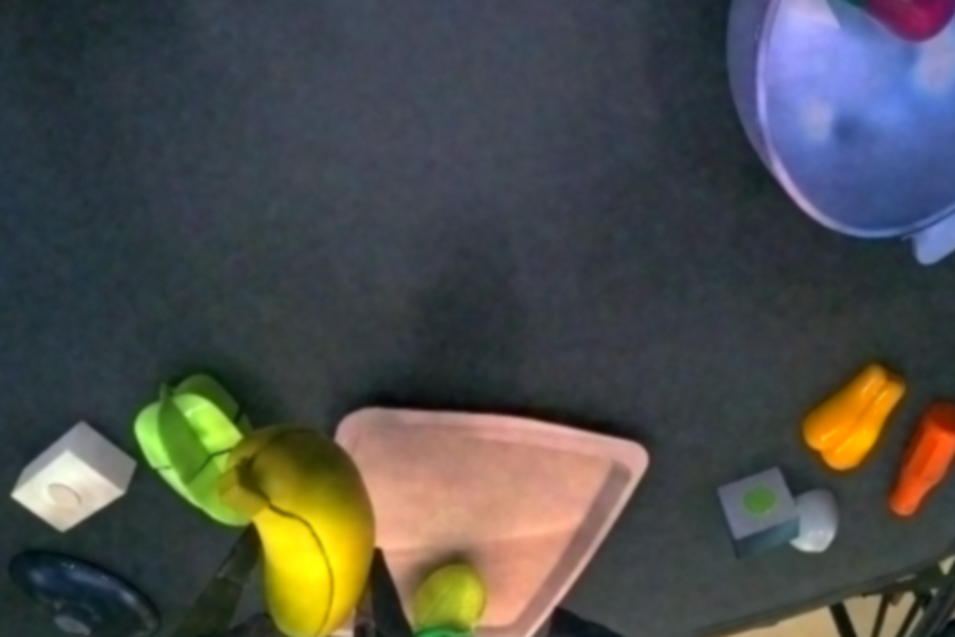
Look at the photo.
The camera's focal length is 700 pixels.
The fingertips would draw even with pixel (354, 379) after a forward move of 169 mm.
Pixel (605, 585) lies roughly 312 mm from the fingertips.
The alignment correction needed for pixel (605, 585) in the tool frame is 113 mm right and 179 mm down.
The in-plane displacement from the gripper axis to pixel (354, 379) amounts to 29 mm left and 11 mm down.
